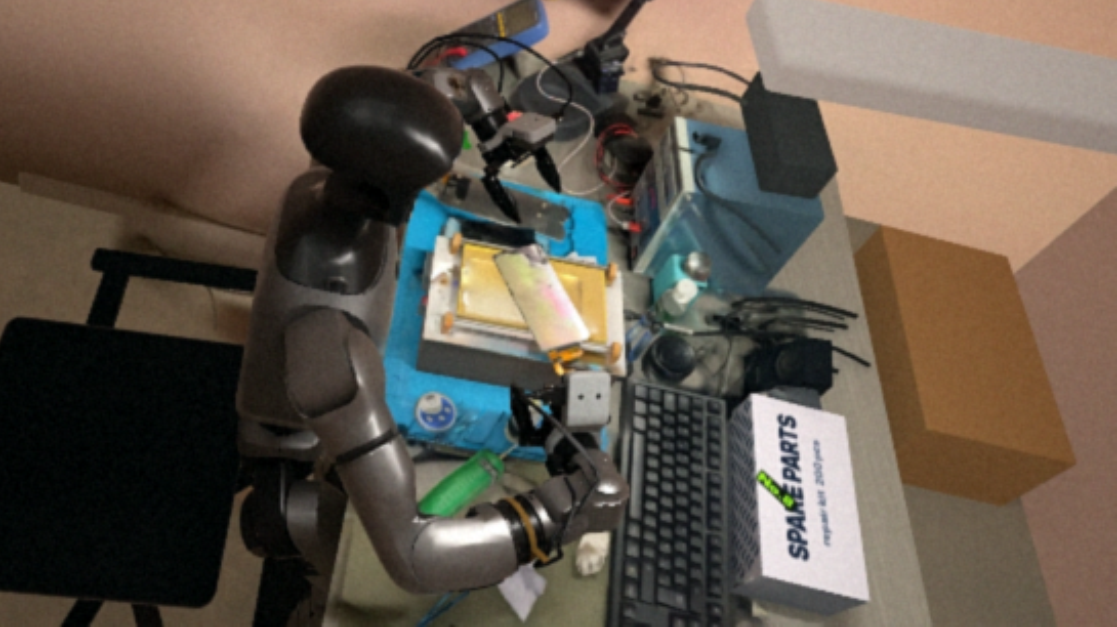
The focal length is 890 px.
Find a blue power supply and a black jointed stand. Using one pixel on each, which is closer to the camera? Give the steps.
Blue power supply: at (738, 265), depth ≈ 133.2 cm
Black jointed stand: at (609, 64), depth ≈ 150.2 cm
Comparison: 133.2 < 150.2
Answer: blue power supply
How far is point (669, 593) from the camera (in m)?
1.038
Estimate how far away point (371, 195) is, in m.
0.850
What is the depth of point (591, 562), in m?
1.037
